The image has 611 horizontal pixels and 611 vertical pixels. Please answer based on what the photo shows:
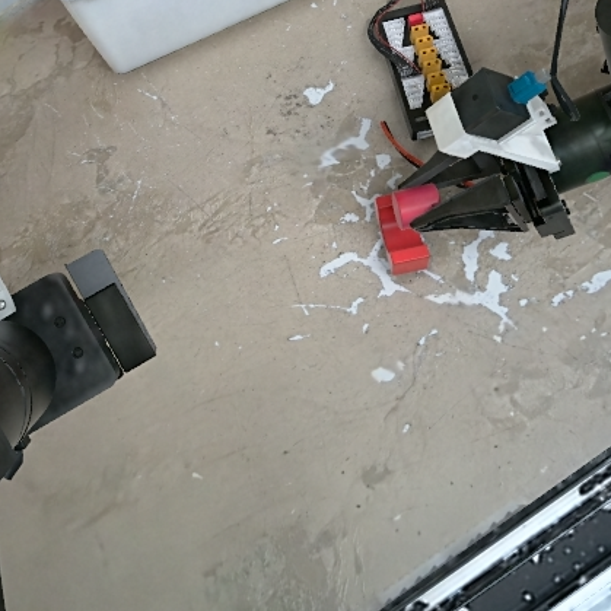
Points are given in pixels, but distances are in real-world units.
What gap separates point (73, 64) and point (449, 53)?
0.39 m

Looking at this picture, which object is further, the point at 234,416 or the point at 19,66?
the point at 19,66

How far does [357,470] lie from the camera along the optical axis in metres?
0.51

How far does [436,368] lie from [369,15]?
0.35 metres

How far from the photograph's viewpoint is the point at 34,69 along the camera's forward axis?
2.136 feet

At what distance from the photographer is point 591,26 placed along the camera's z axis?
0.59m

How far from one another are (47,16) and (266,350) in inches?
18.24

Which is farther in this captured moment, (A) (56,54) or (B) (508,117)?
(A) (56,54)

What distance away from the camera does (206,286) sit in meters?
0.56

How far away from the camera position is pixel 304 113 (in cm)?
60.0

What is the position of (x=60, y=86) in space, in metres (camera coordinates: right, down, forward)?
(-0.260, -0.231, 0.640)

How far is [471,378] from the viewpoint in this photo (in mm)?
518

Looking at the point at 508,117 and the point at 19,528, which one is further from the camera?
the point at 19,528

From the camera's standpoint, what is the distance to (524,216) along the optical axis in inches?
17.81

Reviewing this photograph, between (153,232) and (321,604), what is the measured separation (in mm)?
323

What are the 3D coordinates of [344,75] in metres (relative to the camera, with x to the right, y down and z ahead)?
(0.038, -0.224, 0.608)

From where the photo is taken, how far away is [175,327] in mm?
552
